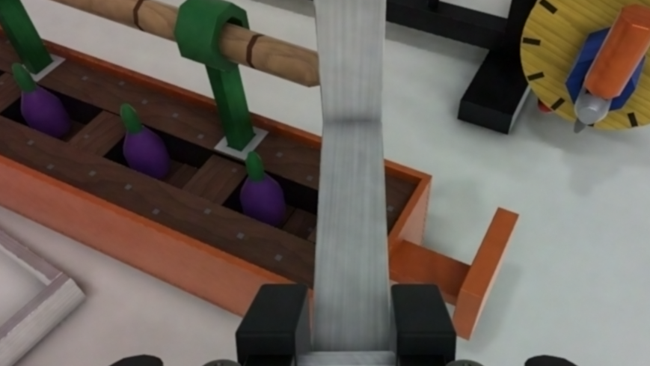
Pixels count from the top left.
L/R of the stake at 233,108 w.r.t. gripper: Left.
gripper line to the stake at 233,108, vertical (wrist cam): Up 28 millimetres.
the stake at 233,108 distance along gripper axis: 123 millimetres.
